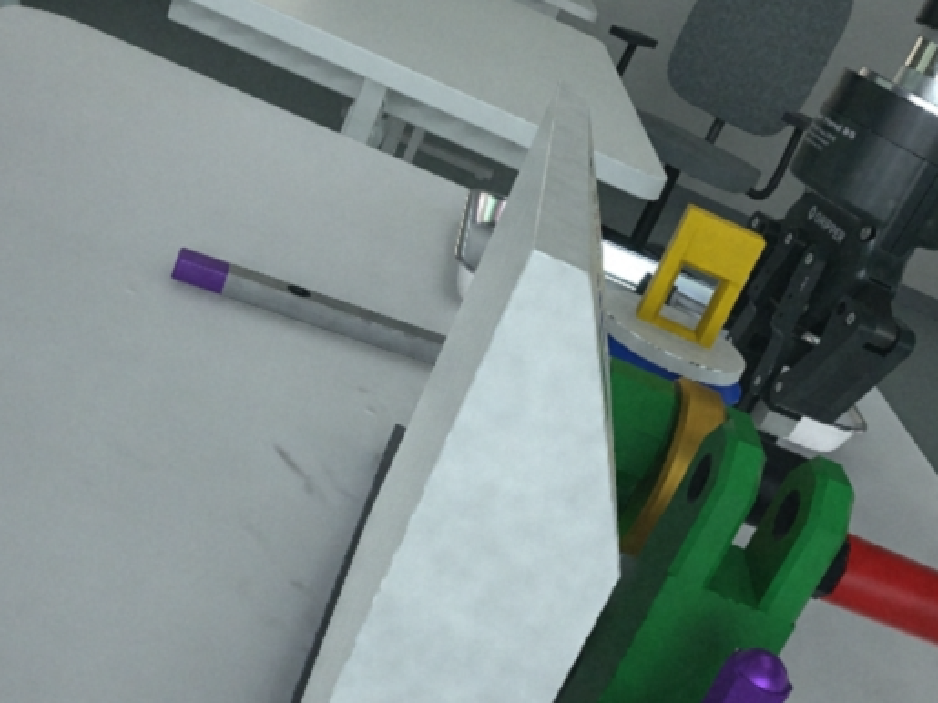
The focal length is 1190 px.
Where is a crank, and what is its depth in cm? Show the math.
Location: (904, 580)
Endpoints: (899, 631), (927, 564)
Size in the image = sqrt((927 - 899)**2 + (631 - 564)**2) = 73 px
Physical size ~ 1.7 cm
Distance = focal length * physical size / size in the image = 1190 * 1.7 / 73 = 27.7 cm
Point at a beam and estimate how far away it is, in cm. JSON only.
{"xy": [219, 283], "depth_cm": 47.3}
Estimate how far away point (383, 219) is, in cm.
66.2
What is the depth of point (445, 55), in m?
1.287
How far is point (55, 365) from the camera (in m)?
0.376
